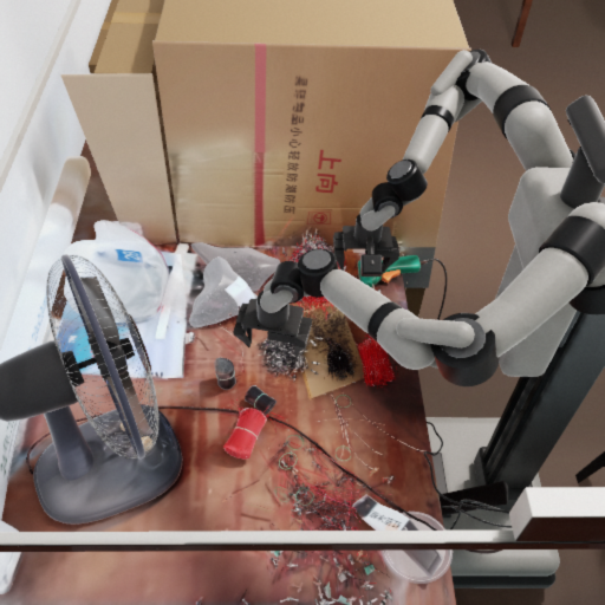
Question: So how far away from us is the blue-white printed sheet at (x=161, y=358) in this picture?
A: 1.05 m
B: 1.51 m
Answer: B

Question: How long would a straight line from pixel (x=401, y=192) to the brown cardboard sheet at (x=316, y=388) be?
A: 0.94 m
B: 3.87 m
C: 1.91 m
D: 0.46 m
Answer: D

Question: Of pixel (x=429, y=239) and the brown cardboard sheet at (x=316, y=388), which has the smaller depth?
A: pixel (x=429, y=239)
B: the brown cardboard sheet at (x=316, y=388)
Answer: B

Question: Along the viewing direction, how far away is the black desk fan at (x=44, y=382)?
A: 3.49 m
B: 1.89 m
C: 1.02 m
D: 6.46 m
Answer: C

Question: So how far is the blue-white printed sheet at (x=161, y=358) from the label packet at (x=376, y=519)?
A: 2.81 m
B: 1.29 m
C: 0.59 m
Answer: C

